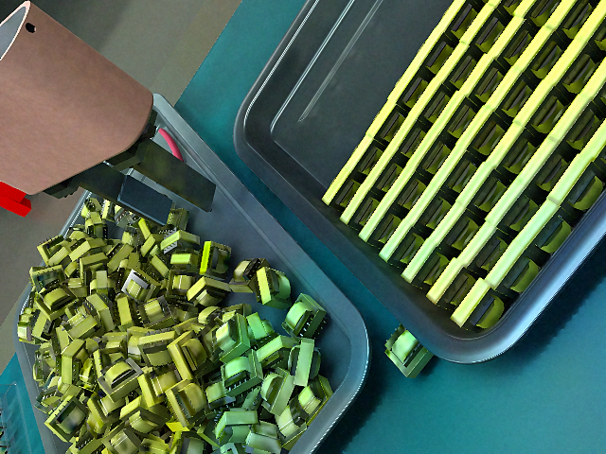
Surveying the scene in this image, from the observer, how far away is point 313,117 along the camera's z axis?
461 mm

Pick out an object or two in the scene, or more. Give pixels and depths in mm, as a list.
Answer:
- component (405, 97): 381 mm

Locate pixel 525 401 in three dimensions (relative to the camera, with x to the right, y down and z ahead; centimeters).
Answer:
(10.7, 8.4, 30.5)

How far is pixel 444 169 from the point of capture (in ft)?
1.13

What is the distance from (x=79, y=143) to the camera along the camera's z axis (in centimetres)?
36.6

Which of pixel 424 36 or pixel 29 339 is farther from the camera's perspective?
pixel 29 339

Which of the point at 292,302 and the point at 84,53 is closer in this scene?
the point at 84,53

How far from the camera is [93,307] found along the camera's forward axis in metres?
0.47

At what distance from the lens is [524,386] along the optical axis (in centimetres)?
30.7

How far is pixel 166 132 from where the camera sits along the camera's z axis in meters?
0.58

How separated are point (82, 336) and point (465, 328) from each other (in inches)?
11.26

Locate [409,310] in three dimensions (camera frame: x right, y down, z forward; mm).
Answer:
(57, 45, 338)

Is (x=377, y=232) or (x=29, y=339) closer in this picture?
(x=377, y=232)

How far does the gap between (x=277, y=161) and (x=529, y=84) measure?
187 mm

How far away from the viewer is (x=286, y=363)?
15.53 inches

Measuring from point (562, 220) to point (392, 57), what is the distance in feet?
0.60

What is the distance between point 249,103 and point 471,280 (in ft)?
0.79

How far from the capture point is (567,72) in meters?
0.31
